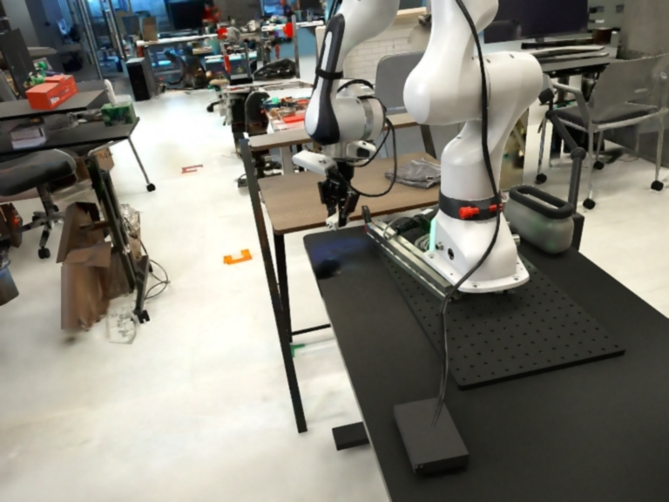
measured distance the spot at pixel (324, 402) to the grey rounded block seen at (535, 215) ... 1.01 metres
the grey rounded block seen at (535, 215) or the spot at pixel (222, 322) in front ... the grey rounded block seen at (535, 215)
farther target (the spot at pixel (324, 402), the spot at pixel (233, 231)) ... the spot at pixel (233, 231)
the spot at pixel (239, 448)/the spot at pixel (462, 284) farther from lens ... the spot at pixel (239, 448)
